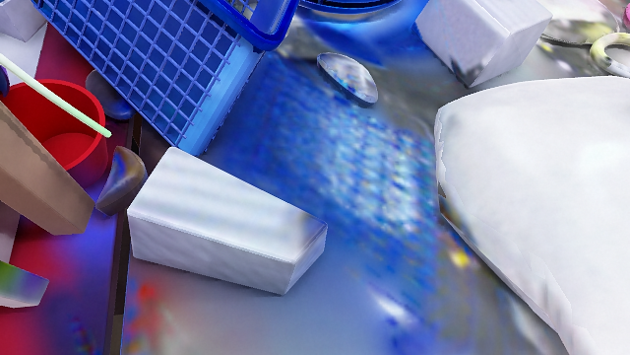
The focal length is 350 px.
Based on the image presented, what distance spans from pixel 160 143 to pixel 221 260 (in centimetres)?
16.1

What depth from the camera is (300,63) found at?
1.474 feet

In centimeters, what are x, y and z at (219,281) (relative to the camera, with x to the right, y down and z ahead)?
(-8.6, 9.3, 31.6)

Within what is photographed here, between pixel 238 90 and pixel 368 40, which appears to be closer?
pixel 238 90

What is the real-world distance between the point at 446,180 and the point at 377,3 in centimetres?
29.6

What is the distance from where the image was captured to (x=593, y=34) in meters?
0.573

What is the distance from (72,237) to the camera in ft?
1.014

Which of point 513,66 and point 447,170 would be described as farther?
point 513,66

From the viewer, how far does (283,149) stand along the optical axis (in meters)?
0.389

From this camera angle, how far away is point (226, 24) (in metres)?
0.275

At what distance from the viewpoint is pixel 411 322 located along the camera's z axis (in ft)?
1.092

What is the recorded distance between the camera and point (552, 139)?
333mm

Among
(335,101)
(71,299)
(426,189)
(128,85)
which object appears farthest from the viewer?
(335,101)

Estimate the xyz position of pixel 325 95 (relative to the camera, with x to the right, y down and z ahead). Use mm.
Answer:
(13, -101, 434)

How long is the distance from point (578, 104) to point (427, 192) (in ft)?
0.550

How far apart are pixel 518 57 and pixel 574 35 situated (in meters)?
0.160

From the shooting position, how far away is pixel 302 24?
0.481m
